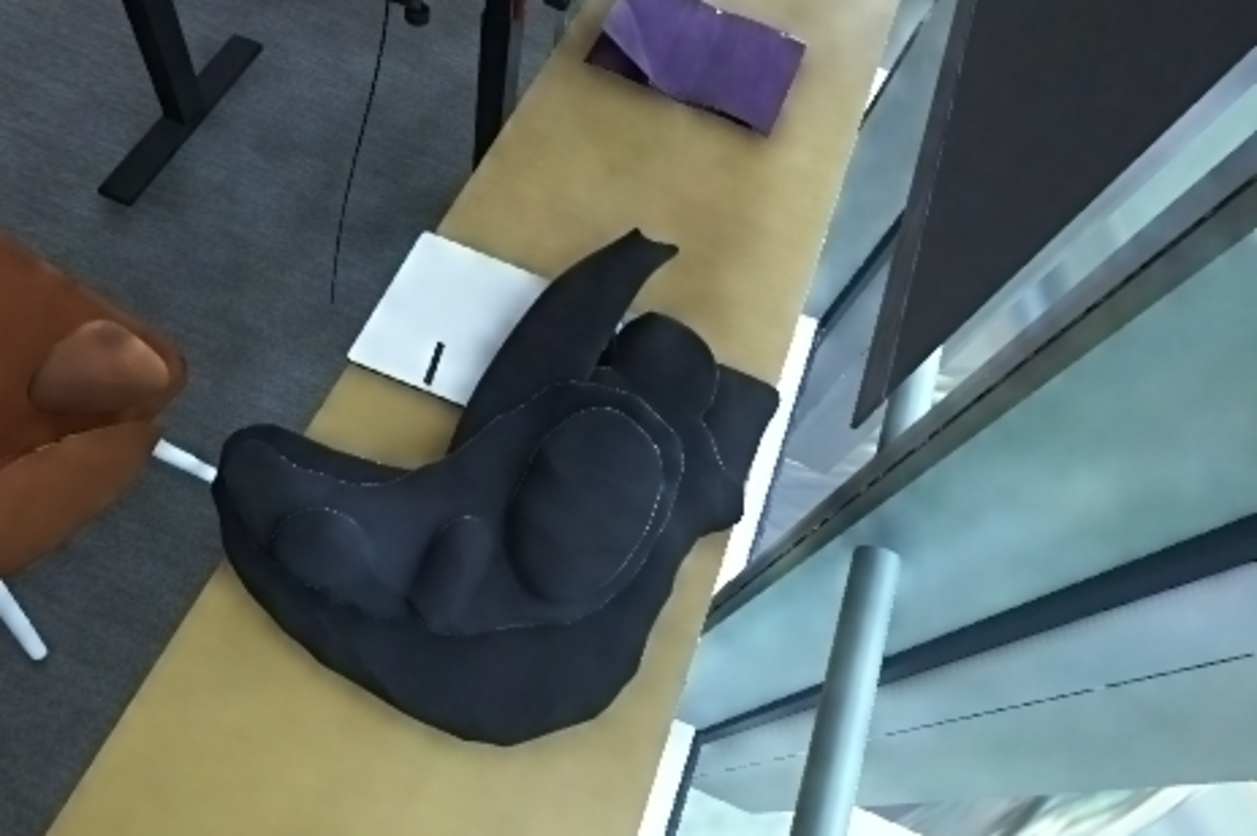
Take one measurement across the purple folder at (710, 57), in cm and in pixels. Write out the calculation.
Actual span ≈ 29.2 cm
Edges: (608, 15), (790, 91)
Apparent span = sqrt((790 - 608)^2 + (91 - 15)^2) = 197 px
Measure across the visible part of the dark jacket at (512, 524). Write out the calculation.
Actual span ≈ 59.1 cm
Edges: (291, 637), (776, 391)
Apparent span = sqrt((776 - 291)^2 + (637 - 391)^2) = 544 px
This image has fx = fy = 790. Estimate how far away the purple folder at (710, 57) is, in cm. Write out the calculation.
Distance from the camera = focal length * actual span / apparent span = 790 * 29.2 / 197 = 117.1 cm
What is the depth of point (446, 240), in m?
0.968
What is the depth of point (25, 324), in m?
1.158
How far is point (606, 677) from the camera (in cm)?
71.9
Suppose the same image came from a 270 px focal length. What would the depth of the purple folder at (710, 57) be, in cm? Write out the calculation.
Distance from the camera = focal length * actual span / apparent span = 270 * 29.2 / 197 = 40.0 cm
